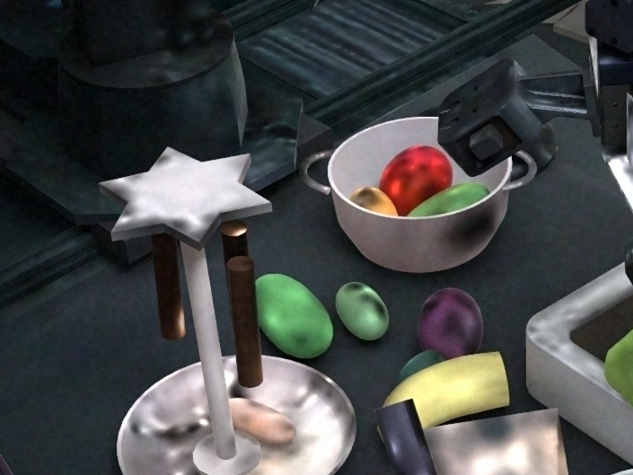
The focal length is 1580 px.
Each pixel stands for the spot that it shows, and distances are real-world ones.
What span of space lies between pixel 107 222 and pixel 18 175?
0.09m

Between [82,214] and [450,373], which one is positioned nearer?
[450,373]

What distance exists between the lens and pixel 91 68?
1.07 m

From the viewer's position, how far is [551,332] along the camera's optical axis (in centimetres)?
91.7

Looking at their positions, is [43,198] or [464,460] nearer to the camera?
[464,460]

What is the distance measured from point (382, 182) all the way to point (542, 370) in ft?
0.69

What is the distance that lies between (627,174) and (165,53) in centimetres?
43.2

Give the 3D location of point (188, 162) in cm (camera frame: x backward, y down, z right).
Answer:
(-82.8, -4.0, -6.7)

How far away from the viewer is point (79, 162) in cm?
111.6

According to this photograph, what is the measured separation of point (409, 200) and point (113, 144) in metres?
0.21

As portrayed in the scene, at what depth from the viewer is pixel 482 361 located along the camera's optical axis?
0.92 m

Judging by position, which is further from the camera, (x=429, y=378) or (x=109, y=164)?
(x=109, y=164)

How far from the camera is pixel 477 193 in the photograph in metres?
1.06

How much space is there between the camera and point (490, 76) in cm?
78.1

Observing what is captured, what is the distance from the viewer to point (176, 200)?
0.80m

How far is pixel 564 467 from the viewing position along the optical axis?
0.74 m

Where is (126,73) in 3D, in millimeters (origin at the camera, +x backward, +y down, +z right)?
(-1066, -111, -129)
